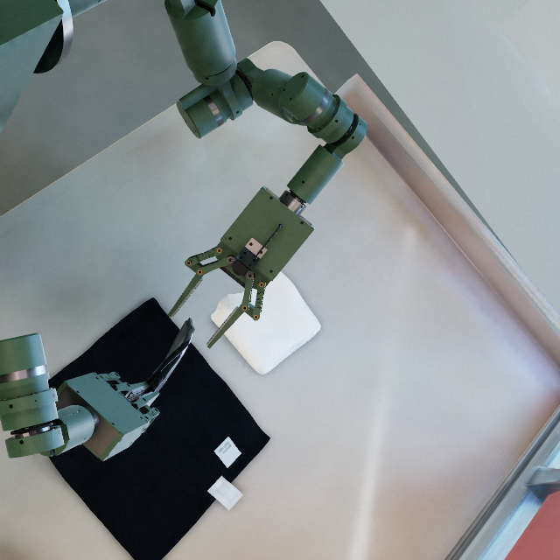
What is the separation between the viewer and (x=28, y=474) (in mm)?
1531

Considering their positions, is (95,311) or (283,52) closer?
(95,311)

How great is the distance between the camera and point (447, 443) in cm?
191.6

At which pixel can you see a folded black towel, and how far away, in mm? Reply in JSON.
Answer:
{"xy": [157, 381], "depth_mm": 1380}

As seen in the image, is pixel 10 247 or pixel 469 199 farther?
pixel 469 199

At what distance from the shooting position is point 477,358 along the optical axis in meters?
2.024

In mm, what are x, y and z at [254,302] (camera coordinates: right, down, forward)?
(-45, 39, 1818)

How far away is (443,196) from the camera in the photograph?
2.059m

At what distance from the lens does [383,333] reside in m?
1.937

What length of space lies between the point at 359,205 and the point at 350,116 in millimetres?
642

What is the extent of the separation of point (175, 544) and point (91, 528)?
0.134 metres

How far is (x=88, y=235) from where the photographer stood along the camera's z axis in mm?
1720

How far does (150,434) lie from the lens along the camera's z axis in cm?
164.0

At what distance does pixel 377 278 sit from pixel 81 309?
1.945 ft

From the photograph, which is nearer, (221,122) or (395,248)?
(221,122)

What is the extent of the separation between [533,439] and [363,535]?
1.476ft

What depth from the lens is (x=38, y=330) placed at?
1.619m

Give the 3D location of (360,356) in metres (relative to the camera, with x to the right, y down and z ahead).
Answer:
(0.145, 0.139, 1.893)
